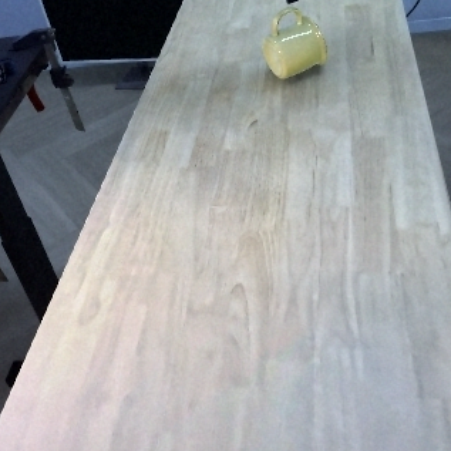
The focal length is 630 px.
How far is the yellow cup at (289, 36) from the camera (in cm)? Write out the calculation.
Actual size ≈ 11.4 cm
Edges: (280, 11), (303, 70)
Size in pixels = √((303 - 280)² + (70 - 11)²) = 63 px
Depth = focal length × actual size / size in pixels = 630 × 11.4 / 63 = 114.0 cm
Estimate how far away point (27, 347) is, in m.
1.692
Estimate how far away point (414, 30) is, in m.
2.632
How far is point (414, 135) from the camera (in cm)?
95.1
